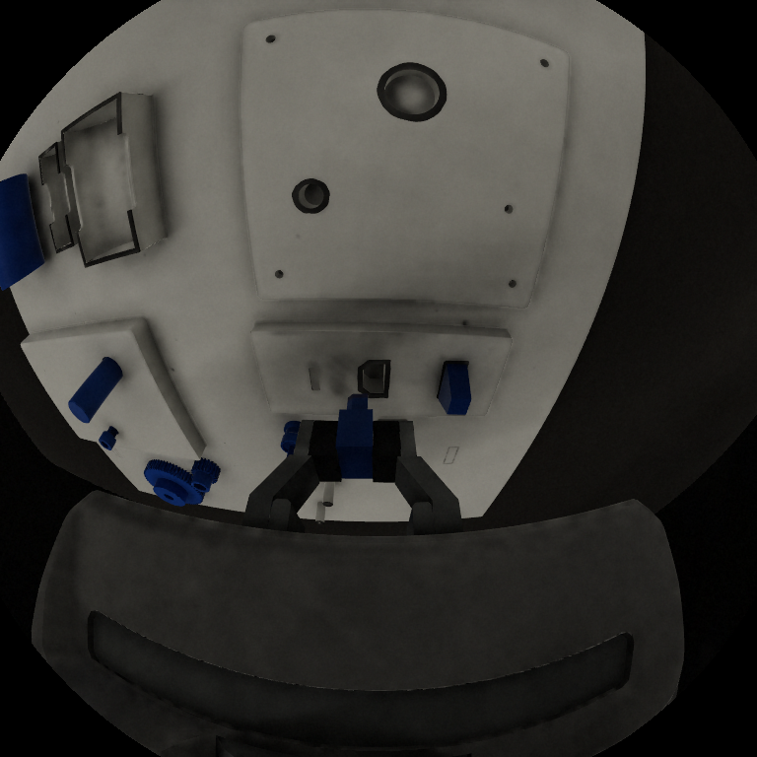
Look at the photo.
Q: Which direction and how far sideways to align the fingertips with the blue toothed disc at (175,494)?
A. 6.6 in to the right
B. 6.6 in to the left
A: B
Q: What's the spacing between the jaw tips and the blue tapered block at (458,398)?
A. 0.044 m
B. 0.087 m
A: A
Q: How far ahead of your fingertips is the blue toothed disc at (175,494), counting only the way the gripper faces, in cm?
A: 1.5 cm.
